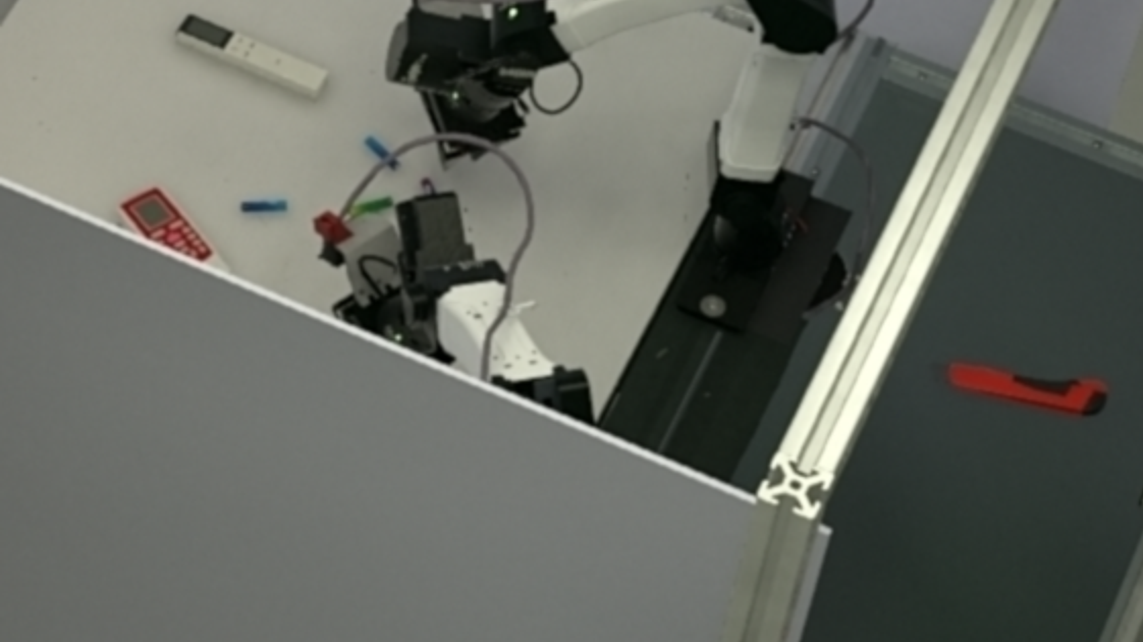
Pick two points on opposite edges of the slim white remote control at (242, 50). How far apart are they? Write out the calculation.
Physical size ≈ 15.4 cm
Edge pixels: (179, 26), (325, 83)
Size in the image = √((325 − 179)² + (83 − 26)²) = 157 px
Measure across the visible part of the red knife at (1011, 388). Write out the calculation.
Physical size ≈ 16.3 cm
Edge pixels: (935, 379), (1105, 400)
Size in the image = √((1105 − 935)² + (400 − 379)²) = 171 px
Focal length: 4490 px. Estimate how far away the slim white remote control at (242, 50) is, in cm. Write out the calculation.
Depth = focal length × physical size / size in the image = 4490 × 15.4 / 157 = 440.4 cm
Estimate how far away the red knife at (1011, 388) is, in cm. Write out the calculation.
Depth = focal length × physical size / size in the image = 4490 × 16.3 / 171 = 428.0 cm
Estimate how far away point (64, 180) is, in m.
4.26
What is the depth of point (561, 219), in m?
4.31
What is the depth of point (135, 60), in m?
4.36
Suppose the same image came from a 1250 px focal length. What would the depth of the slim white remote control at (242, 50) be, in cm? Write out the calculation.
Depth = focal length × physical size / size in the image = 1250 × 15.4 / 157 = 122.6 cm
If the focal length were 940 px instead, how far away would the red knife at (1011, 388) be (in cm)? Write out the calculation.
Depth = focal length × physical size / size in the image = 940 × 16.3 / 171 = 89.6 cm
